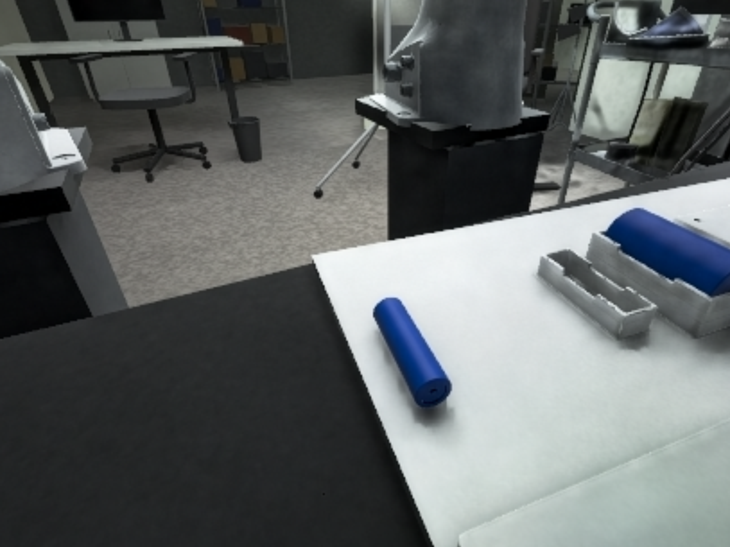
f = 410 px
Range to the blue thick cylinder at (653,235)? -> 0.197 m
To pick up the blue thin cylinder at (429,373), how wide is it across? -> 0.014 m
Not the pixel distance, the real one: how far is the blue thin cylinder at (429,373) from the blue thick cylinder at (653,235)? -> 0.136 m
